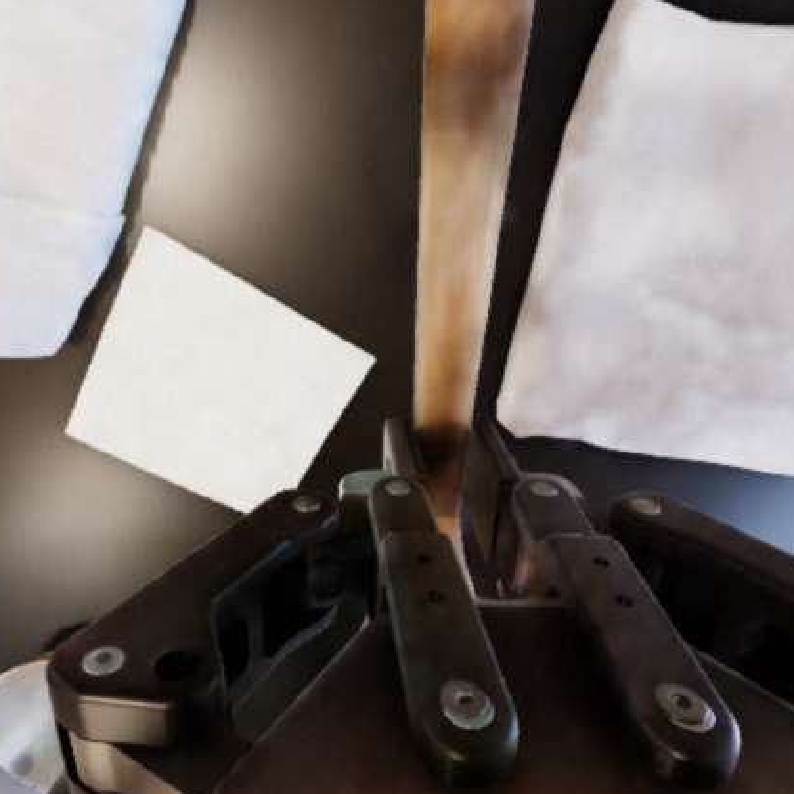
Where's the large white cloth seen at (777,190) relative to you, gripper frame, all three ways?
228 mm right, then 56 mm up, then 224 mm forward
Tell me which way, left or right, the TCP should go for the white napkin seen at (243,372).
left
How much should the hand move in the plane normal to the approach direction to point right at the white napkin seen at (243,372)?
91 mm left, then 62 mm down
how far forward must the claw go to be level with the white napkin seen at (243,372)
251 mm
